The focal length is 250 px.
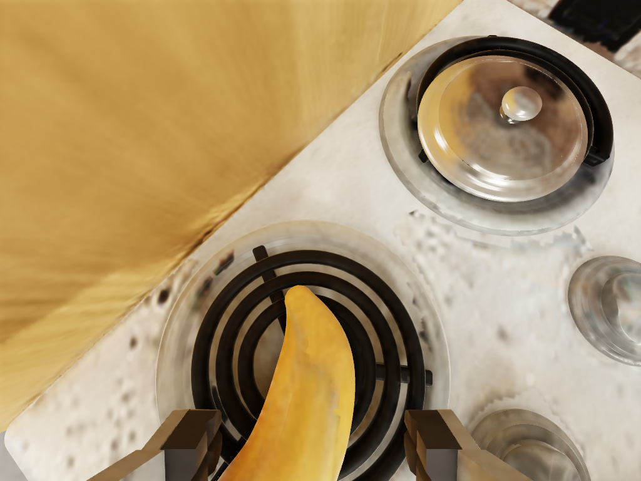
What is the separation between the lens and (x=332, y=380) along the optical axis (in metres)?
0.08

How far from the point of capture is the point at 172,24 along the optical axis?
0.06 m

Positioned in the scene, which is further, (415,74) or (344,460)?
(415,74)

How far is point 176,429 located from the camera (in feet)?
0.24

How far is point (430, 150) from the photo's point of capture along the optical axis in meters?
0.12

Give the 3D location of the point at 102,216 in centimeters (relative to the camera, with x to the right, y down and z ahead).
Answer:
(-6.6, -0.7, 7.7)

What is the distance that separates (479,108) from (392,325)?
111 mm

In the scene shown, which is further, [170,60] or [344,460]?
[344,460]

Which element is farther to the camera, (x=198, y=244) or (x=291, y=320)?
(x=198, y=244)

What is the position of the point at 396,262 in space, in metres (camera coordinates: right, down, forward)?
(0.036, 0.010, 0.121)

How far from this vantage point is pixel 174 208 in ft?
0.32

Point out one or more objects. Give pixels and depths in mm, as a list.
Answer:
- silver pot cover (489, 134): 119 mm
- yellow banana (297, 442): 69 mm

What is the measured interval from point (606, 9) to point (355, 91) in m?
0.15

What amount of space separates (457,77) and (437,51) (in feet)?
0.13

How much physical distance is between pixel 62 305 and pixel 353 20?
154 millimetres

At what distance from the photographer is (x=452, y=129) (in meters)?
0.12

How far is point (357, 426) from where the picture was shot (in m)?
0.10

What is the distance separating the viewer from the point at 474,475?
63 millimetres
